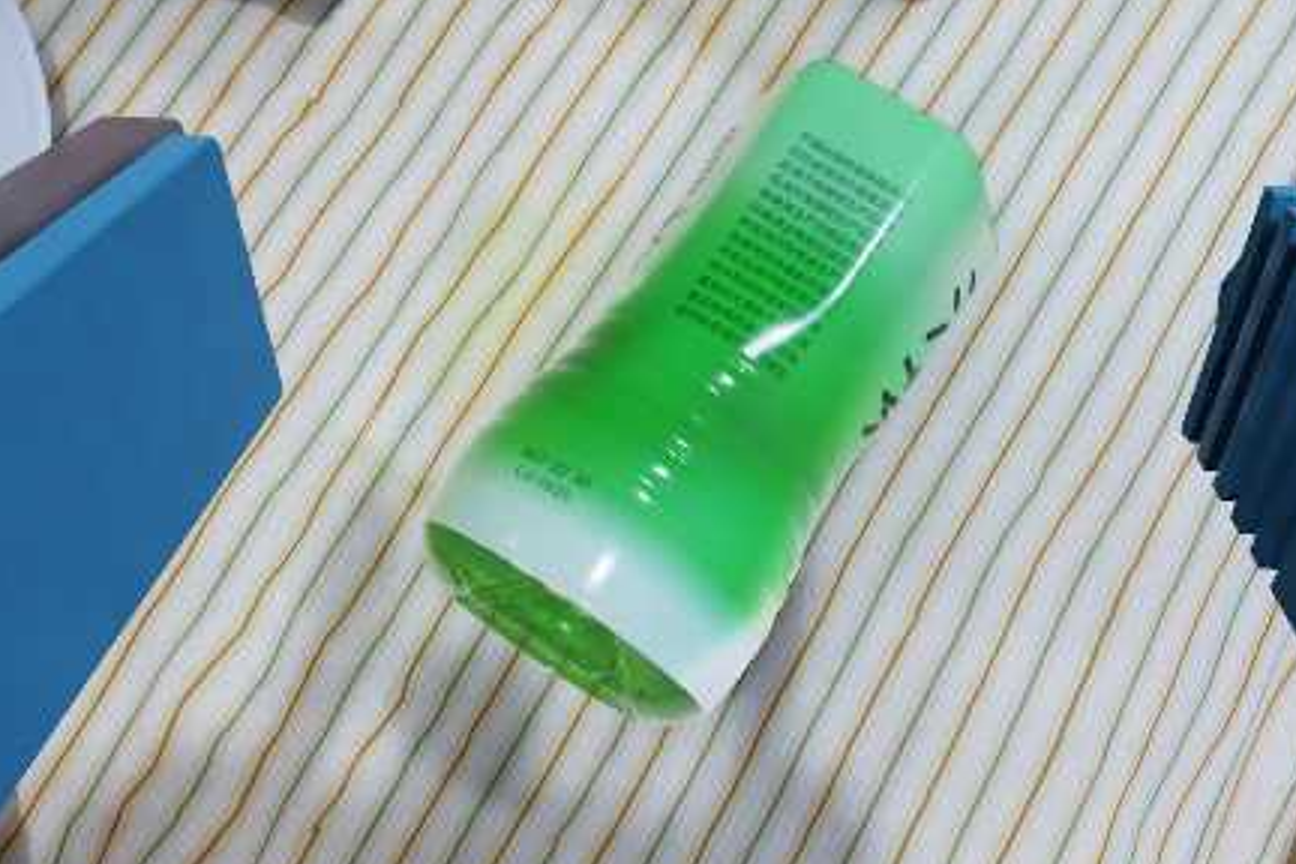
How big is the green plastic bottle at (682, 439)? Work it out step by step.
Actual span ≈ 12.5 cm
Endpoints: (536, 659), (908, 102)
Apparent span = √((908 - 536)² + (659 - 102)²) = 670 px
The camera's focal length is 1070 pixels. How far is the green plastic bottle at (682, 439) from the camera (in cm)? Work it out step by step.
Depth = focal length · actual span / apparent span = 1070 · 12.5 / 670 = 20.0 cm
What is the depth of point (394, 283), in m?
0.256
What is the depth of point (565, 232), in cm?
26.0
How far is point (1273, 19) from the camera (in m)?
0.265
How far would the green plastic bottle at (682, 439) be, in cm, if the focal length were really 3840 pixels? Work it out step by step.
Depth = focal length · actual span / apparent span = 3840 · 12.5 / 670 = 71.6 cm
